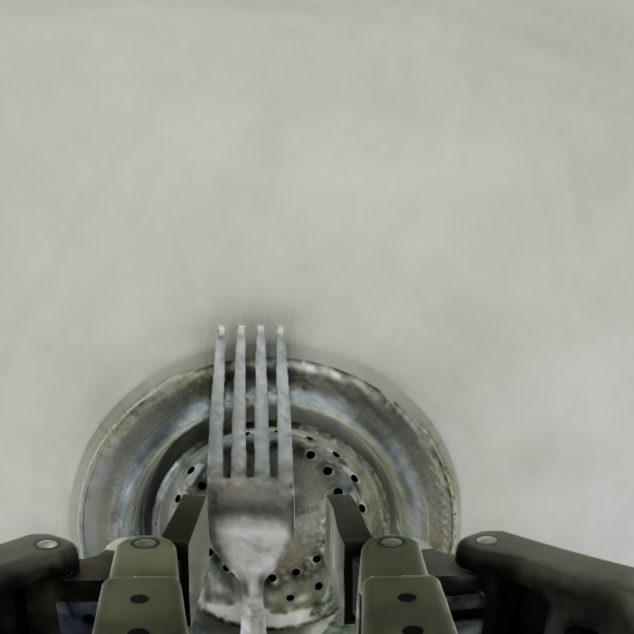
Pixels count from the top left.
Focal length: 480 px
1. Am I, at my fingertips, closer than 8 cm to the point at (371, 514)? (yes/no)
yes
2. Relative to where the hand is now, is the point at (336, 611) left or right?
right
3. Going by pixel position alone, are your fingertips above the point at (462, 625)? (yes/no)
yes
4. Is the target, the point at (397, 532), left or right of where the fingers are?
right
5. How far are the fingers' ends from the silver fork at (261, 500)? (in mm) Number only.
11
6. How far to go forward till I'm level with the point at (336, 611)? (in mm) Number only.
18
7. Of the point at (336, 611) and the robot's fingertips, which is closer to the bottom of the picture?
the point at (336, 611)
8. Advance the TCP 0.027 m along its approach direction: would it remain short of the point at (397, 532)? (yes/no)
no
